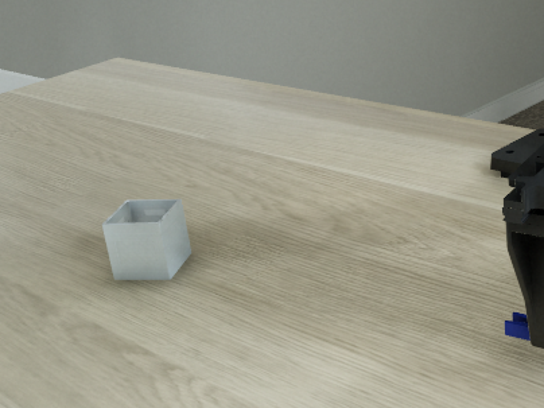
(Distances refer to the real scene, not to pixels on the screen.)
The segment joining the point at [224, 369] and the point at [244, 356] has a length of 15 mm.
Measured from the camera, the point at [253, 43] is 2381 mm away.
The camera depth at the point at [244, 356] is 539 mm.
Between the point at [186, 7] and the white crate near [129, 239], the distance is 1667 mm.
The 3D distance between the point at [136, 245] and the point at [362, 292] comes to 146 mm.
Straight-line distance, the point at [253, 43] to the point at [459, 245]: 1806 mm.
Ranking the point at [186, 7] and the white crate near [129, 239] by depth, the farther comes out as the point at [186, 7].
